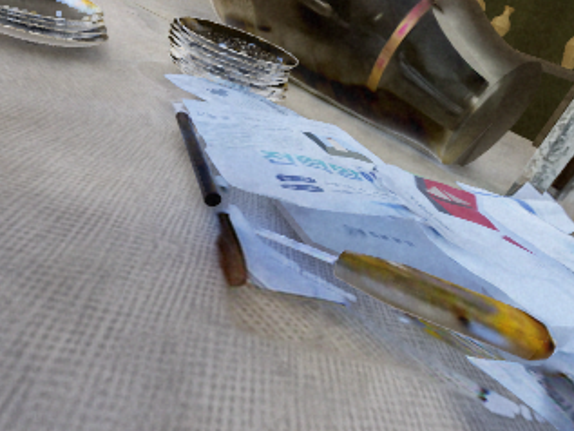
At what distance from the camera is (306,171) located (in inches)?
12.99

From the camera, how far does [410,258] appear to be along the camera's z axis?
0.999 feet

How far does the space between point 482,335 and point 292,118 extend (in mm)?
381

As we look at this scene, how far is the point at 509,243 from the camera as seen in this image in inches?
11.74

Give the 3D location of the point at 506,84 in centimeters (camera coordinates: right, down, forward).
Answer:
(43.1, -25.0, 66.3)

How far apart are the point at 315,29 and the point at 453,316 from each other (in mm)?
805

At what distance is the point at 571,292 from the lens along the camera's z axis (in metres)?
0.246

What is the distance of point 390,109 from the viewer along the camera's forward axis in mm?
821

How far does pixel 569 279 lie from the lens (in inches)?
10.36

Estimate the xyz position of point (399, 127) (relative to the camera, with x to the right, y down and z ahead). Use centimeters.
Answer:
(28.2, -20.7, 84.7)

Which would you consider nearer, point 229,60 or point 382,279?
point 382,279

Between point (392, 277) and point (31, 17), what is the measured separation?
0.551 meters

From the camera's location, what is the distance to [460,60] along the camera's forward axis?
2.292 feet

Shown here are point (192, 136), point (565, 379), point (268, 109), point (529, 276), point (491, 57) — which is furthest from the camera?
point (491, 57)

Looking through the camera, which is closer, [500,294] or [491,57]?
[500,294]

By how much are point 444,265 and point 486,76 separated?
53.1 centimetres

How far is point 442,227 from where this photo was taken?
27.5cm
